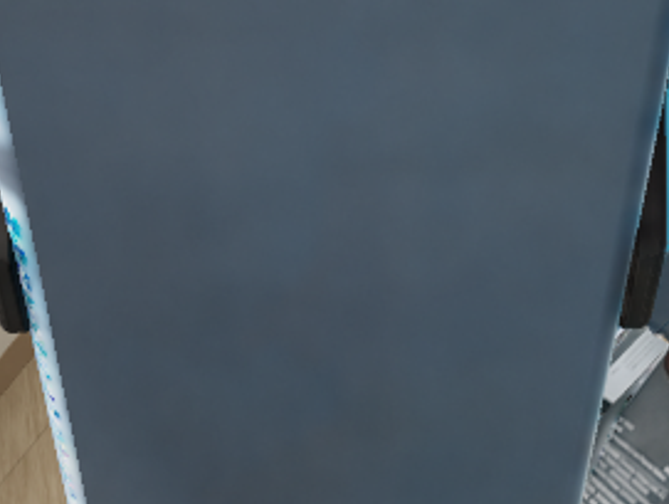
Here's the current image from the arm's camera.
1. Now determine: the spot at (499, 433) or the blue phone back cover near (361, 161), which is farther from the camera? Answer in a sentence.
In terms of distance to the camera, between the spot at (499, 433) and the blue phone back cover near (361, 161) the larger belongs to the spot at (499, 433).
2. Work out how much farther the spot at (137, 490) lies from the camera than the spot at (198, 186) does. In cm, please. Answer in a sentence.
From the camera, the spot at (137, 490) is more distant than the spot at (198, 186) by 3.4 centimeters.
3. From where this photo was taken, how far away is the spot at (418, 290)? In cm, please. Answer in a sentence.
The spot at (418, 290) sits 13.9 centimeters from the camera.
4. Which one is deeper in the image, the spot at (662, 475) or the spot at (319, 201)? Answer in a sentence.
Between the spot at (319, 201) and the spot at (662, 475), the greater distance from the camera belongs to the spot at (662, 475).
